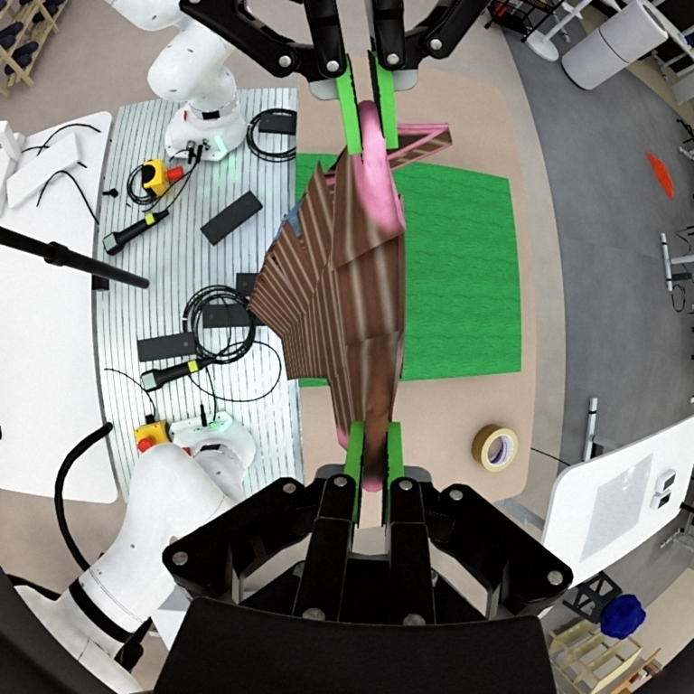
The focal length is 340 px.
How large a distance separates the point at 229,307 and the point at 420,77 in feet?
2.611

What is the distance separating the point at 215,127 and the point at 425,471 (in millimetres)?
825

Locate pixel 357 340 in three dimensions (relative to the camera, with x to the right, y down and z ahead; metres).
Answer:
(0.006, -0.004, 0.194)

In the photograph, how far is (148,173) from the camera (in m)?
0.647

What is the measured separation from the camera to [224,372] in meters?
0.790

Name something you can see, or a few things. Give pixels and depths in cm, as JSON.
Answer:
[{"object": "white table", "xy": [572, 524], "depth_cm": 93.4}, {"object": "grey rectangular sheet", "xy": [609, 511], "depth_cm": 97.1}]

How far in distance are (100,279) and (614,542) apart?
2109 mm

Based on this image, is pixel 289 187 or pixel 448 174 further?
pixel 289 187

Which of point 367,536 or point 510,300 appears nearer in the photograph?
point 510,300

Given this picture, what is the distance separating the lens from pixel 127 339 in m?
0.736

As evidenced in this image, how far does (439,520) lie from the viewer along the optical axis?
110mm

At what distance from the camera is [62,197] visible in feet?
2.265

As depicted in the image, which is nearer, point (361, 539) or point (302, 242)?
point (302, 242)

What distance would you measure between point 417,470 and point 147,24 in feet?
2.301

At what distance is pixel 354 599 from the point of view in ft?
0.253

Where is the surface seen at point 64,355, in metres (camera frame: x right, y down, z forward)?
(-0.785, 0.024, 0.723)

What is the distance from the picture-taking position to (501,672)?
27mm

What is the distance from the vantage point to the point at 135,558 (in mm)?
331
